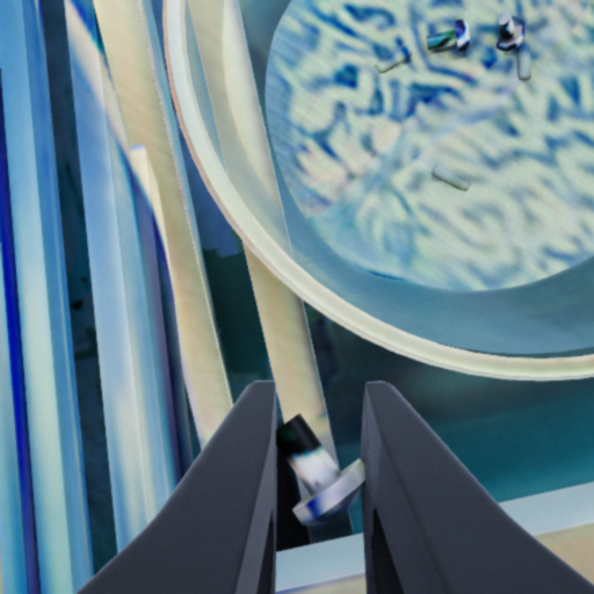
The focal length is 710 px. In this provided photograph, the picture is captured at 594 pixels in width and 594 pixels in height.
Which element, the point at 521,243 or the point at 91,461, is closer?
the point at 521,243

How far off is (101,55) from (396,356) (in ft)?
0.40

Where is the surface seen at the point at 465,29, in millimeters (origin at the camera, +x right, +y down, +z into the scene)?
(46, -72, 193)

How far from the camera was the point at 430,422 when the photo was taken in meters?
0.23

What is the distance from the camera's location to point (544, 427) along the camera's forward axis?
0.22 m

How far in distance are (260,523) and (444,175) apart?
15.2cm

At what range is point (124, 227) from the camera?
0.526 ft

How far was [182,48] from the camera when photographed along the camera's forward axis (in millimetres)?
145

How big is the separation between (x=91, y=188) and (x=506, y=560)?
0.440 ft

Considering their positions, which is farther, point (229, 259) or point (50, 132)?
point (229, 259)

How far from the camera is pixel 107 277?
15.5 centimetres

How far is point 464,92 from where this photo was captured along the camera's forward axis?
200mm

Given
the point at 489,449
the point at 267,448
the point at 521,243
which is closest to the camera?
the point at 267,448

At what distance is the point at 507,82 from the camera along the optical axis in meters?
0.20

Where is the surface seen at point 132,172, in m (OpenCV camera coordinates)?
(-0.039, -0.030, 0.171)

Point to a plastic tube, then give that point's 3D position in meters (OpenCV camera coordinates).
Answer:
(136, 469), at (-0.033, 0.035, 0.145)

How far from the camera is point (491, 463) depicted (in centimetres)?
22.4

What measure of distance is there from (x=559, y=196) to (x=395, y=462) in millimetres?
150
